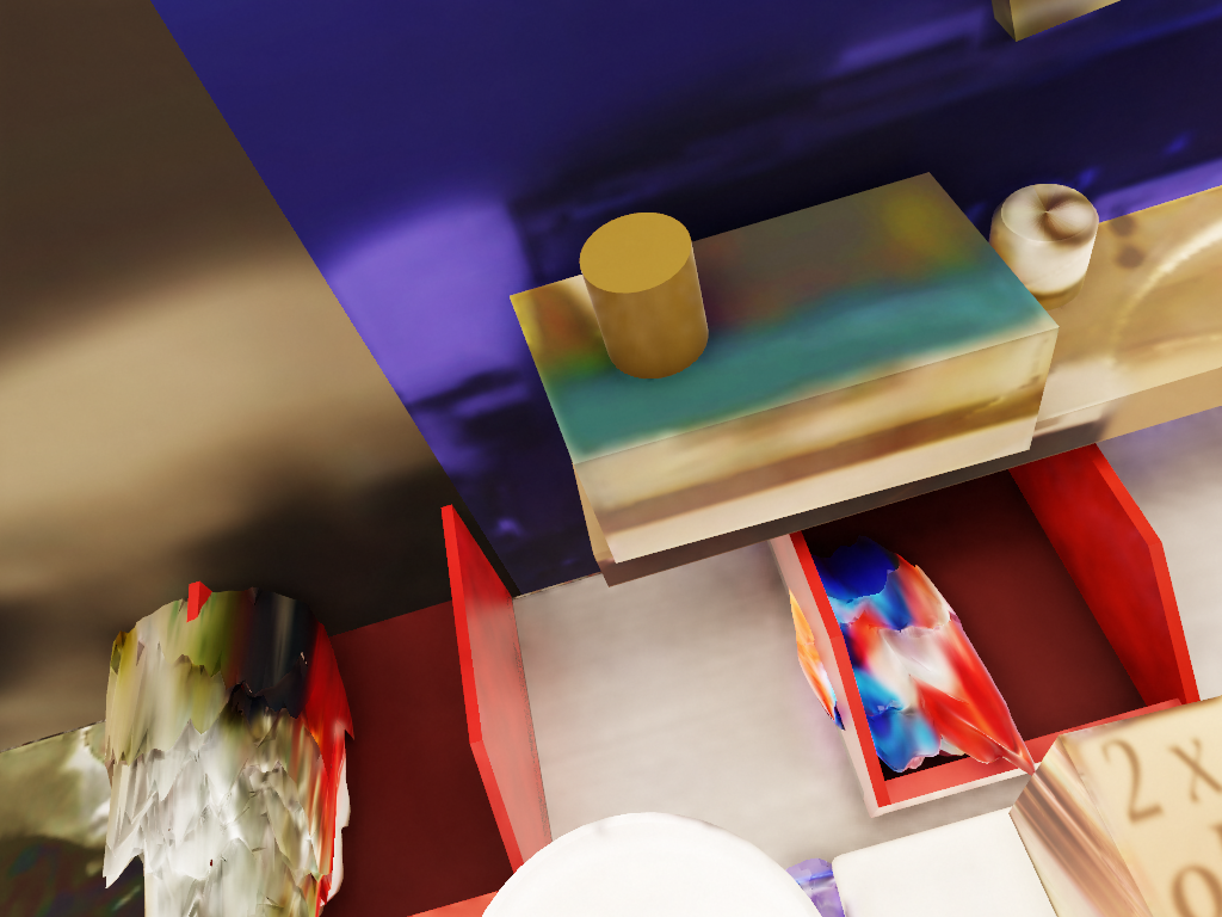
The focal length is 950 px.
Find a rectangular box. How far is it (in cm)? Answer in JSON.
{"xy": [802, 370], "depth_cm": 22.6}
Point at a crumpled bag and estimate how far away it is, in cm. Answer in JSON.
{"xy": [260, 804], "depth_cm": 28.3}
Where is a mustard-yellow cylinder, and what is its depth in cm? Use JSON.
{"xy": [629, 272], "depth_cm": 21.4}
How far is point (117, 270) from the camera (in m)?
0.237
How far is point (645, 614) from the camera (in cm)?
38.2
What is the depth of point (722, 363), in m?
0.232
